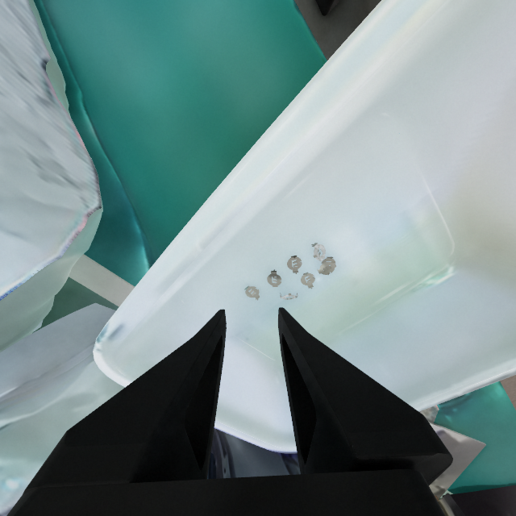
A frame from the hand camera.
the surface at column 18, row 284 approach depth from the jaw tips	1.9 centimetres.
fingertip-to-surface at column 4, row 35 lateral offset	Left by 15.2 centimetres.
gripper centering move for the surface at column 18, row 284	Left by 15.3 centimetres and up by 1.4 centimetres.
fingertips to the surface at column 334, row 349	Right by 11.8 centimetres, down by 15.5 centimetres and forward by 9.4 centimetres.
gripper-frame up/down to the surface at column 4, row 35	Up by 15.8 centimetres.
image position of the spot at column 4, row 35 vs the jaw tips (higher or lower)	Higher.
